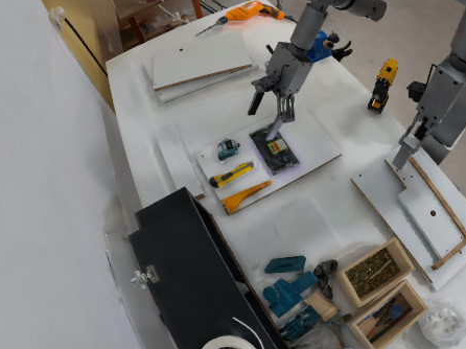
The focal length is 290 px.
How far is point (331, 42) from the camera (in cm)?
106.3
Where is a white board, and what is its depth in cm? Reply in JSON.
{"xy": [300, 131], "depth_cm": 90.6}
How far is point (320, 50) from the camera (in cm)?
107.5
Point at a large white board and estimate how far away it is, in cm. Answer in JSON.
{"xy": [380, 184], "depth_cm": 76.5}
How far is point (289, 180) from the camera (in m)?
0.815
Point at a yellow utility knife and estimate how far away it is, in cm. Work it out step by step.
Pixel: (217, 180)
Edges: (210, 184), (256, 164)
Apparent size = sqrt((256 - 210)^2 + (184 - 164)^2) = 50 px
True size ≈ 14.8 cm
Depth = focal length * true size / apparent size = 290 * 14.8 / 50 = 85.8 cm
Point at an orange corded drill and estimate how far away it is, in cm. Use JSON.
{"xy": [249, 7], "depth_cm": 125.7}
